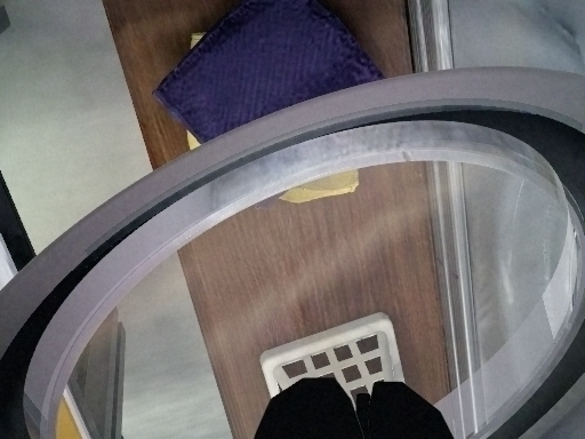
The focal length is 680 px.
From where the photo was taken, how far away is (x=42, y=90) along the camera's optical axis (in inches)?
19.84

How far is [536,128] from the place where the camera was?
235 millimetres

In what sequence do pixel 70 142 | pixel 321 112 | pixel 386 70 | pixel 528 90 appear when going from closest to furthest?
1. pixel 528 90
2. pixel 321 112
3. pixel 386 70
4. pixel 70 142

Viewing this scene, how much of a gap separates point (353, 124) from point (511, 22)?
8.5 cm

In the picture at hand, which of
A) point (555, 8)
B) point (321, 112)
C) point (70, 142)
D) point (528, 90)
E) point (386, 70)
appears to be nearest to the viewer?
point (528, 90)

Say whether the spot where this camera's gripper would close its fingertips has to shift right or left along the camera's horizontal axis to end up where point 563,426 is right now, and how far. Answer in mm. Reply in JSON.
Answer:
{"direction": "right", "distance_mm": 35}

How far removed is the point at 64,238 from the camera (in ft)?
0.895

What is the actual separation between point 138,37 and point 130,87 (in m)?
0.029

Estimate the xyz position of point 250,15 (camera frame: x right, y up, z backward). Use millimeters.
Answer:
(-23, 111, -367)

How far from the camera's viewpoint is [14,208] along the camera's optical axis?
1.033 ft

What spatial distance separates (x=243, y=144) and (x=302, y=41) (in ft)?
0.356

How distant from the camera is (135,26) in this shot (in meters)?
0.375

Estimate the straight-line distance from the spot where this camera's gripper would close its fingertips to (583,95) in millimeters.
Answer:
144

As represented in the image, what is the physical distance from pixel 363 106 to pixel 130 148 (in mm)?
297

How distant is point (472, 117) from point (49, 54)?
34.9 centimetres

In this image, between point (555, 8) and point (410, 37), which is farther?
point (410, 37)

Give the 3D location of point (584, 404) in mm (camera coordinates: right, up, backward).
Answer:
(49, -31, -113)

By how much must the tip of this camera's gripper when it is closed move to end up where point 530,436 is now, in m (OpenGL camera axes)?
(0.032, -0.009, -0.007)

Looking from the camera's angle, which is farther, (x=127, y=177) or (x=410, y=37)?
(x=127, y=177)

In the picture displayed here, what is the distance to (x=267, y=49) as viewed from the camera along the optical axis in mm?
378

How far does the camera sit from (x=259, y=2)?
1.196 ft

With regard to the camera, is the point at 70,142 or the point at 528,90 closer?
the point at 528,90

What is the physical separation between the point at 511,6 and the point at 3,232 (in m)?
0.253

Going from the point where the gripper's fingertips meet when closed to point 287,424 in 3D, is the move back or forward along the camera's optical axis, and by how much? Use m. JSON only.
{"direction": "back", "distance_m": 0.019}

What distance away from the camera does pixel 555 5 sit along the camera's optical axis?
26.4cm

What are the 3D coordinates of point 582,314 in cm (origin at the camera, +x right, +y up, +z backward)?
(6.7, -2.2, -15.6)

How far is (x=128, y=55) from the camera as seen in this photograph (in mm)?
380
